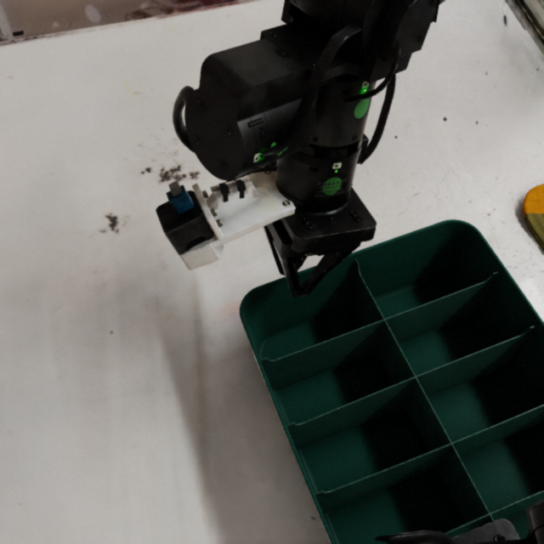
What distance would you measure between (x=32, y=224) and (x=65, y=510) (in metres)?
0.318

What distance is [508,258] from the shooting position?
68.9 centimetres

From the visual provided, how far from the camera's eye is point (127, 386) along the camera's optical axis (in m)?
0.631

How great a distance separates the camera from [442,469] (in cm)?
56.4

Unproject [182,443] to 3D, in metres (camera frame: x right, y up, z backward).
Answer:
(-0.081, -0.155, -0.600)

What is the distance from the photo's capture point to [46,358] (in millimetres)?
650

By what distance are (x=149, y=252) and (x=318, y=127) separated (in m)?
0.332

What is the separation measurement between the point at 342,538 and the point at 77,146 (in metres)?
0.532

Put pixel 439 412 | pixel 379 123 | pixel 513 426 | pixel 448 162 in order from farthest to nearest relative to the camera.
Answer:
pixel 448 162 → pixel 439 412 → pixel 513 426 → pixel 379 123

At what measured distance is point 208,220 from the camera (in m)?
0.458

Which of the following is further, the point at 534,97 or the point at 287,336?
the point at 534,97

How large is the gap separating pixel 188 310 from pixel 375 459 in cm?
23.4

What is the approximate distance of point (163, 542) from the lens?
55.6 cm

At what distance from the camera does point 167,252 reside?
0.710 meters

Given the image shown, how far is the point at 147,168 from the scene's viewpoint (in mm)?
773

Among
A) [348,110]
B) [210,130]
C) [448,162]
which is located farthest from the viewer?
[448,162]

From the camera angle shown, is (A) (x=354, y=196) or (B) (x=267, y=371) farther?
(B) (x=267, y=371)

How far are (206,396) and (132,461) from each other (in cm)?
8.8

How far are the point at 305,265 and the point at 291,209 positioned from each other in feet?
0.744

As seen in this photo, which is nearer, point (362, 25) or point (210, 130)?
point (362, 25)

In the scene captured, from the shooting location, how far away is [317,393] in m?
0.618

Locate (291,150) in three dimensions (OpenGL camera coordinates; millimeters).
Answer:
(12, 75, -408)

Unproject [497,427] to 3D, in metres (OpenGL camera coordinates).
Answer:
(0.182, -0.125, -0.534)
